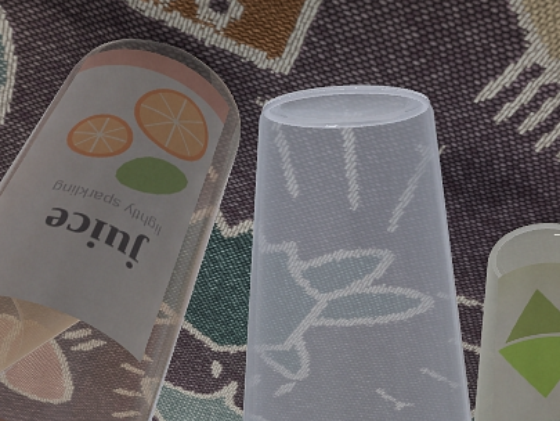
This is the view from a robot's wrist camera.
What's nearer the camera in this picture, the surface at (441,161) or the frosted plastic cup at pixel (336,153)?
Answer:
frosted plastic cup at pixel (336,153)
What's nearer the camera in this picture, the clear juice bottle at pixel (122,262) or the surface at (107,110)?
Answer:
clear juice bottle at pixel (122,262)
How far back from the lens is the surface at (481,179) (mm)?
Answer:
348
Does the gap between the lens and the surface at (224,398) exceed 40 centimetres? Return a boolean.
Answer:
true
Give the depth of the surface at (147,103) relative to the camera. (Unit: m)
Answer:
0.287
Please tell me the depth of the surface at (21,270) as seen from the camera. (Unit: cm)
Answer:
22.4
